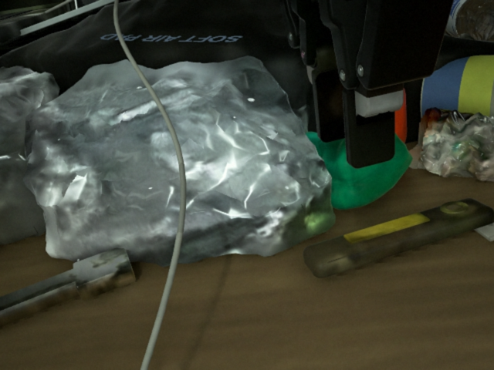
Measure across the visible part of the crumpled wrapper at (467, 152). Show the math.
Physical size ≈ 4.6 cm
Edge pixels: (465, 177), (472, 113)
Apparent size = sqrt((472 - 465)^2 + (177 - 113)^2) = 64 px
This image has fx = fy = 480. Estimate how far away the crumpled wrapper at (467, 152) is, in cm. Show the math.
Depth = focal length * physical size / apparent size = 480 * 4.6 / 64 = 34.5 cm
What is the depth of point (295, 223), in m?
0.277
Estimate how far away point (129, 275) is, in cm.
27.0
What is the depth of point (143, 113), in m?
0.294
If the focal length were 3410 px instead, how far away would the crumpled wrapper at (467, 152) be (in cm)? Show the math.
Depth = focal length * physical size / apparent size = 3410 * 4.6 / 64 = 245.1 cm
